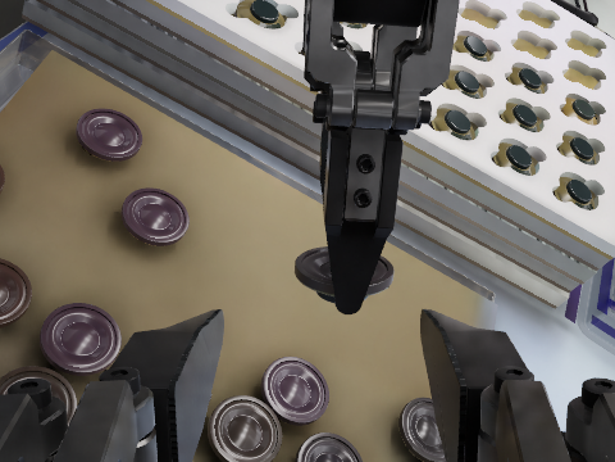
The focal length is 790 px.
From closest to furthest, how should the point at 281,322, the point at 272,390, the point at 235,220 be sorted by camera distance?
the point at 272,390, the point at 281,322, the point at 235,220

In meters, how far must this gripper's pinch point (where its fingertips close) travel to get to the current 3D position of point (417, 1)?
0.08

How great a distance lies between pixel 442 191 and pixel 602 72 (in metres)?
0.22

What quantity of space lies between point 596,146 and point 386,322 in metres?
0.24

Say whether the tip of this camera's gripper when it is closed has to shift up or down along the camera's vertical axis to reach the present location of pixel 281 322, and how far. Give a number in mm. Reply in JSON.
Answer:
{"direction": "down", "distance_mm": 24}

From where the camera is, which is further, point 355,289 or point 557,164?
point 557,164

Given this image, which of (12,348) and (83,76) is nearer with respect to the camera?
(12,348)

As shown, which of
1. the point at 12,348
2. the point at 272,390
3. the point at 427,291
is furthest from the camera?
the point at 427,291

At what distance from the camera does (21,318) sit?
340 mm

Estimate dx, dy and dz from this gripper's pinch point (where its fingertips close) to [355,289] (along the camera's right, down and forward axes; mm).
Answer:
(11, -4, 54)

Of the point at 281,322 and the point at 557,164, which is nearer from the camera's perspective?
the point at 281,322

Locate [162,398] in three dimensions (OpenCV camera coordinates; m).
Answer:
(-0.024, 0.028, 0.132)

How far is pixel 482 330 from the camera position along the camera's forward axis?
6.19 inches

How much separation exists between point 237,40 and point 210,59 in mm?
23

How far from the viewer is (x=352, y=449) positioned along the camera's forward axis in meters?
0.36

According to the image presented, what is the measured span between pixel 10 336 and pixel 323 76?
20.1 cm

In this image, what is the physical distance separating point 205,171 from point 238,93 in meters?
0.08

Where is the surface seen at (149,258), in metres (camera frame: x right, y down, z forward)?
(-0.076, 0.013, 0.385)

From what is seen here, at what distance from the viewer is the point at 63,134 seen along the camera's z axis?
0.41 m

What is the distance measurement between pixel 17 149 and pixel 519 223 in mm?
300

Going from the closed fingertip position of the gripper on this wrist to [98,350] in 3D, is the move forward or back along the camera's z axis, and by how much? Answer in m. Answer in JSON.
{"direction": "forward", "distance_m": 0.144}

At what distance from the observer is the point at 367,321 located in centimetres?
41.8

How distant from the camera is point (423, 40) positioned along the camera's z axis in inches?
8.28

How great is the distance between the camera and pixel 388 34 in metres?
0.26

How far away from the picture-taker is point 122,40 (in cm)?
49.1

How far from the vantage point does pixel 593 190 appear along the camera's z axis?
53.3 cm

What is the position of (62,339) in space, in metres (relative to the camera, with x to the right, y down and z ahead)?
(-0.102, 0.045, 0.332)
